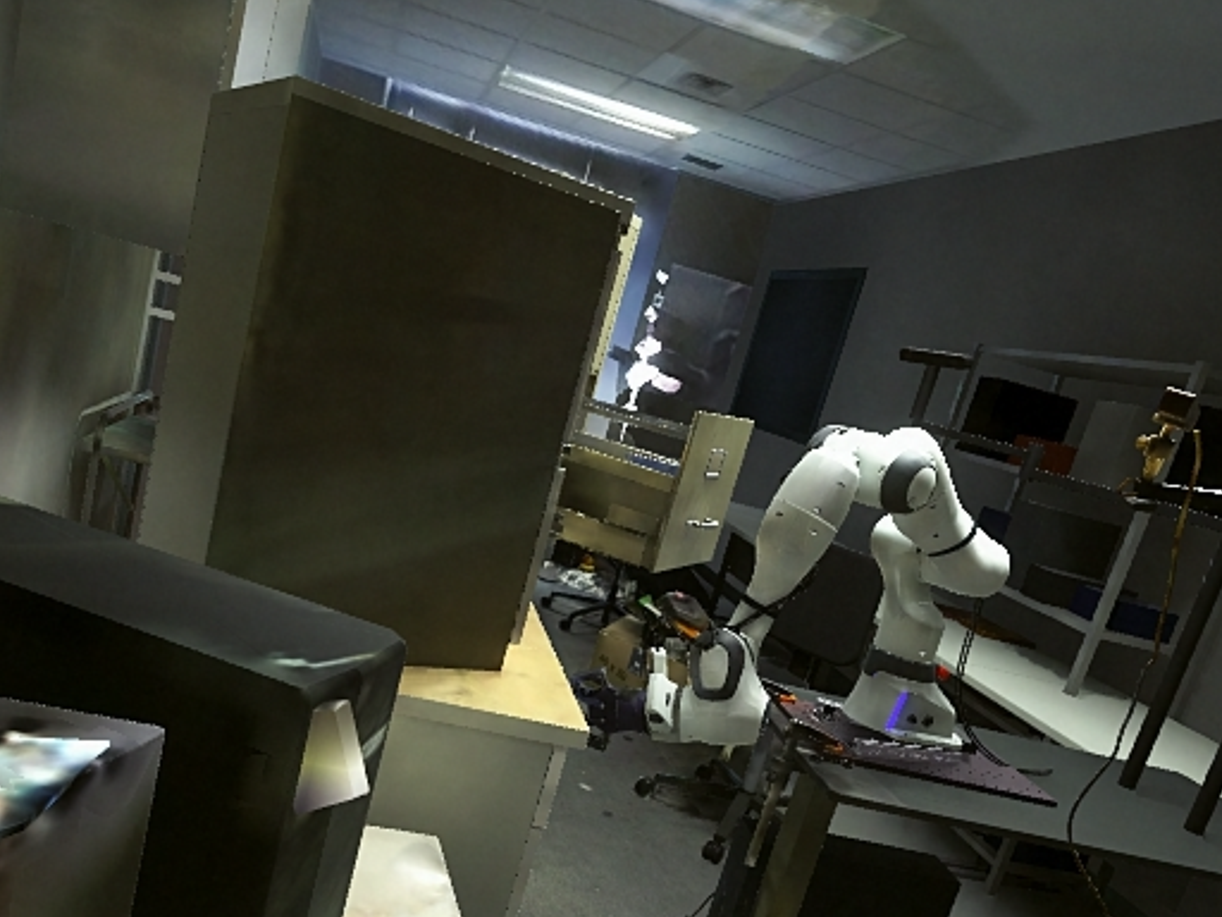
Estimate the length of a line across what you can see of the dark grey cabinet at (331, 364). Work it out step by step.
Actual span ~ 57.2 cm
Opposite edges: (174, 323), (575, 428)
Span in the image = sqrt((575 - 174)**2 + (428 - 323)**2) = 415 px
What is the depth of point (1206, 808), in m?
1.944
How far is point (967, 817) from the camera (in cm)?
172.0
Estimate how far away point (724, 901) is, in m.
2.297
